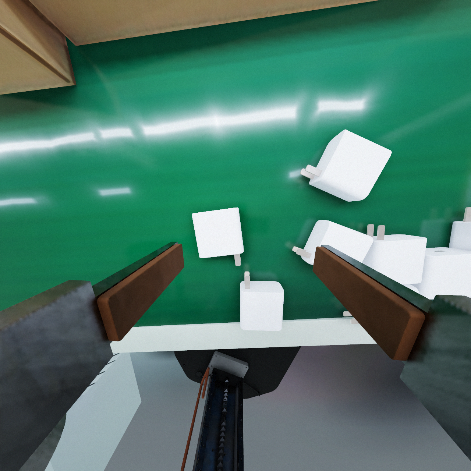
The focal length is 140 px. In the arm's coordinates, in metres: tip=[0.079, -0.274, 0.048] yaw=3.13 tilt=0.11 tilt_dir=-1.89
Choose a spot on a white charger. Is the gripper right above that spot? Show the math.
White charger: at (215, 229)
Spot straight below the gripper: (243, 232)
Gap right in the picture ≈ -0.030 m
Gap up in the picture ≈ 0.008 m
Picture right, in the arm's axes = (cos(yaw), sin(yaw)) = (cos(3.13), sin(3.13)) = (-1.000, 0.012)
Picture up, in the arm's axes = (-sin(yaw), cos(yaw)) = (-0.012, -1.000)
Move = gap right * picture right + gap up * picture up = -0.030 * (-1.000, 0.012) + 0.008 * (-0.012, -1.000) = (0.030, -0.008) m
Target = tip + move = (0.079, -0.274) + (0.030, -0.008) = (0.109, -0.282) m
Distance to move = sqrt(0.030^2 + (-0.008)^2) = 0.031 m
Lined up (within 0.02 m)? 0.031 >= 0.02, so no
